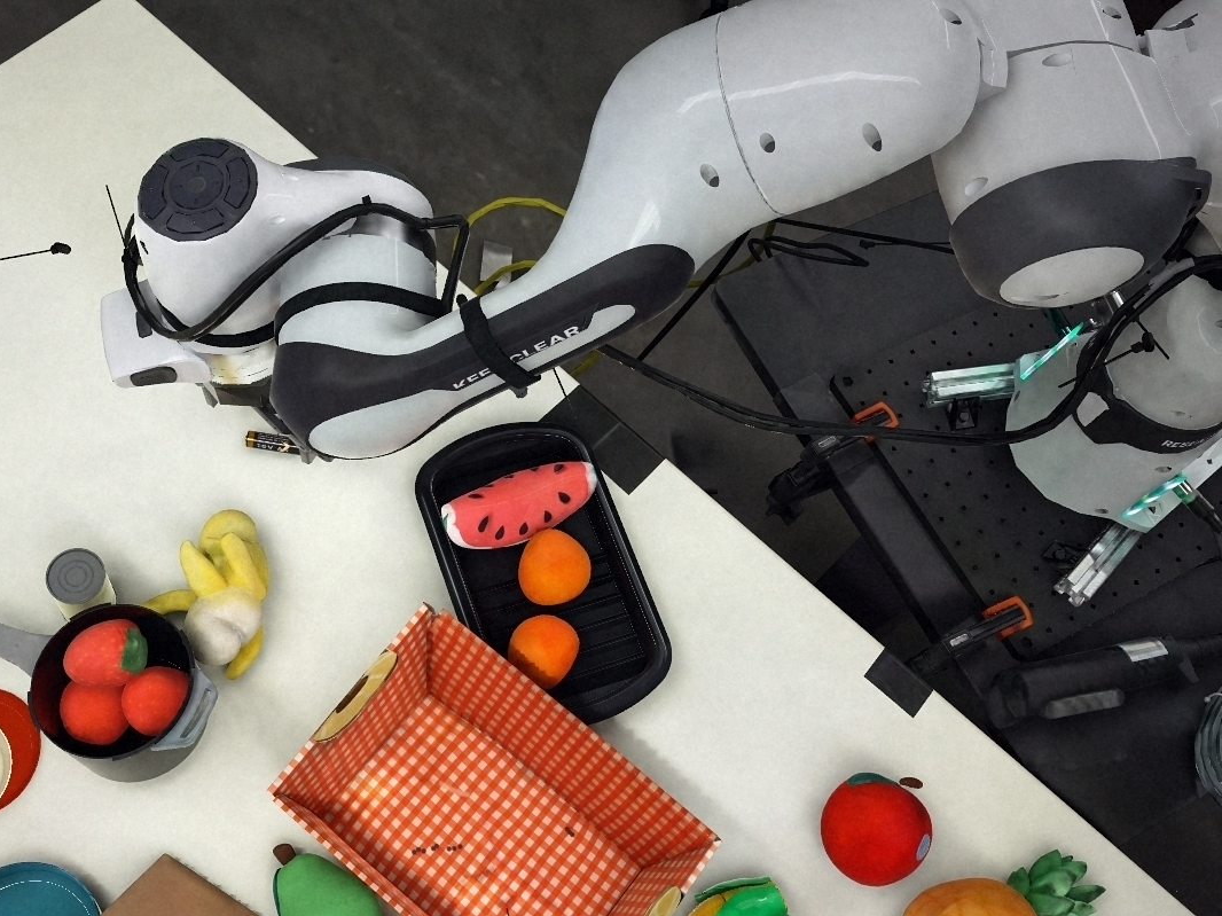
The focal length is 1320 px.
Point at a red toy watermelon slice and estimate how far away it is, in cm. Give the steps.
Position in the image: (535, 510)
Opposite edges: (446, 531), (597, 481)
Size in the image = √((597 − 446)² + (531 − 481)²) = 159 px
True size ≈ 13.1 cm
Distance = focal length × true size ÷ size in the image = 1320 × 13.1 ÷ 159 = 108.8 cm
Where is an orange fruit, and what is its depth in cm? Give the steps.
Position in the image: (538, 648)
Opposite edges: (518, 626), (569, 668)
Size in the image = √((569 − 518)² + (668 − 626)²) = 66 px
True size ≈ 5.3 cm
Distance = focal length × true size ÷ size in the image = 1320 × 5.3 ÷ 66 = 106.0 cm
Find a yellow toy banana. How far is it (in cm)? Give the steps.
Position in the image: (212, 599)
Opposite edges: (178, 556), (262, 616)
Size in the image = √((262 − 178)² + (616 − 556)²) = 103 px
True size ≈ 7.7 cm
Distance = focal length × true size ÷ size in the image = 1320 × 7.7 ÷ 103 = 98.7 cm
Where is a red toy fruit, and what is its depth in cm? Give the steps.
Position in the image: (875, 828)
Opposite edges: (876, 774), (876, 887)
Size in the image = 887 − 774 = 113 px
True size ≈ 8.2 cm
Distance = focal length × true size ÷ size in the image = 1320 × 8.2 ÷ 113 = 95.8 cm
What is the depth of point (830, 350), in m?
1.255
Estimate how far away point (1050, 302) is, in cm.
67.6
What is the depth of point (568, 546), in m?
1.047
